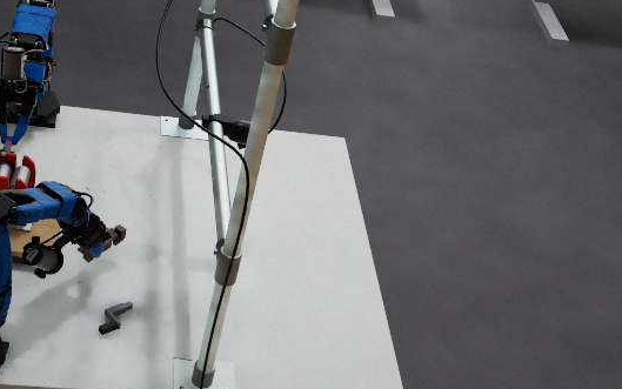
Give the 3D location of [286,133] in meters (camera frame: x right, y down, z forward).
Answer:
(-0.049, -0.122, 2.374)

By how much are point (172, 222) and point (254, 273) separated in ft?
0.588

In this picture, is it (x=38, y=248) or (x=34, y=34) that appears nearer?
(x=38, y=248)

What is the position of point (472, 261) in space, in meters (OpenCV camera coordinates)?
(0.459, 0.191, 3.408)

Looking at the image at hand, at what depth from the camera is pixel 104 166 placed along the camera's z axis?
7.088ft

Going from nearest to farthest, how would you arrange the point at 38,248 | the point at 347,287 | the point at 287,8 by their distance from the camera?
1. the point at 287,8
2. the point at 38,248
3. the point at 347,287

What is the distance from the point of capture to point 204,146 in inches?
89.68

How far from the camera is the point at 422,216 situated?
3.530 metres

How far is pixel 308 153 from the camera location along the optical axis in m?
2.335

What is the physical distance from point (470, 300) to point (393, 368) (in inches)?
55.10

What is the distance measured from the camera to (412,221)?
137.78 inches

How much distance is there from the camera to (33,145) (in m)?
2.165

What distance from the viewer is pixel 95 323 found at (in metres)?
1.837

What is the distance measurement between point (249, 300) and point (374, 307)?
0.215 m

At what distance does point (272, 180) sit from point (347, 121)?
1.647 m

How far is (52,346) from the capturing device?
1.780 meters

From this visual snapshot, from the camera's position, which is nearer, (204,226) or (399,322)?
(204,226)

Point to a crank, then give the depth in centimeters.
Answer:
(105, 329), 181.6 centimeters
